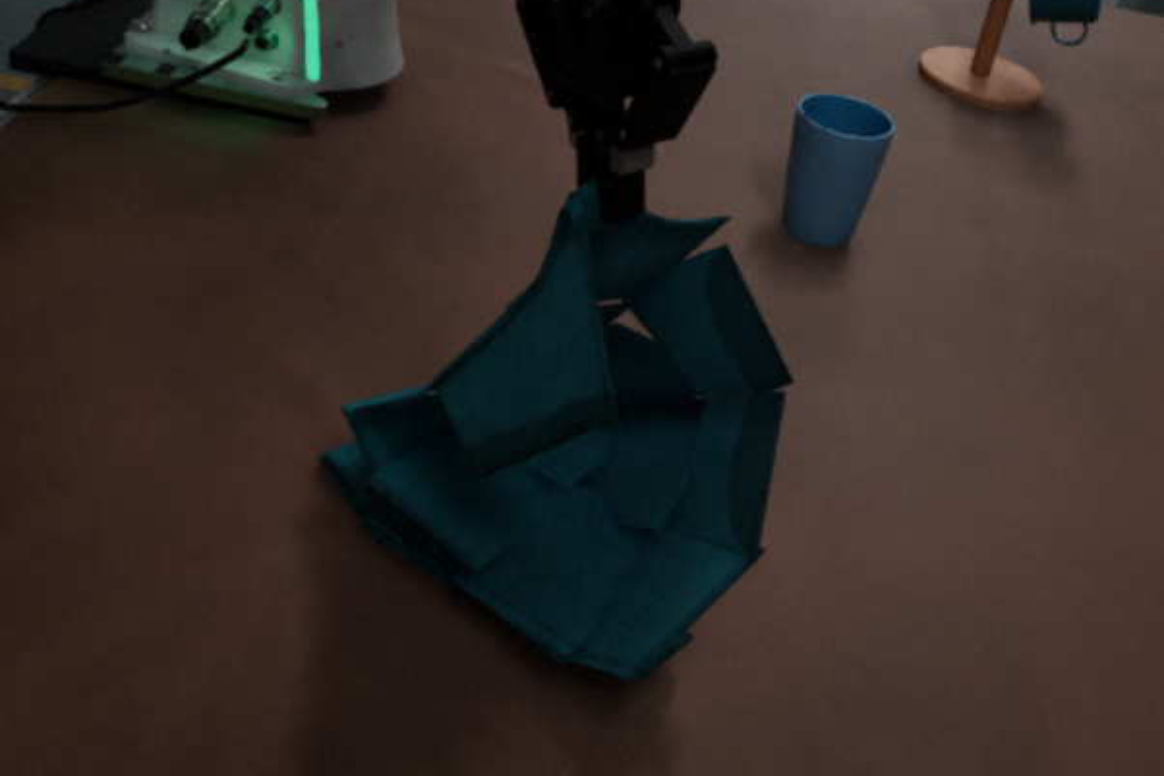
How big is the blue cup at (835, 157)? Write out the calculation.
Physical span ≈ 12.5 cm
Edge pixels: (814, 245), (851, 96)
Span in pixels = √((851 − 814)² + (245 − 96)²) = 154 px
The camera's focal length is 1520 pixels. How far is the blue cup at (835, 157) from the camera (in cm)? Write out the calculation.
Distance = focal length × physical span ÷ span in pixels = 1520 × 12.5 ÷ 154 = 123.4 cm
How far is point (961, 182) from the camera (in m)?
1.381
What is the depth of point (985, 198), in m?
1.363
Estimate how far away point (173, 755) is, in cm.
67.7
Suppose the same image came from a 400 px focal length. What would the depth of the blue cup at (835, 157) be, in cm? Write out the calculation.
Distance = focal length × physical span ÷ span in pixels = 400 × 12.5 ÷ 154 = 32.5 cm
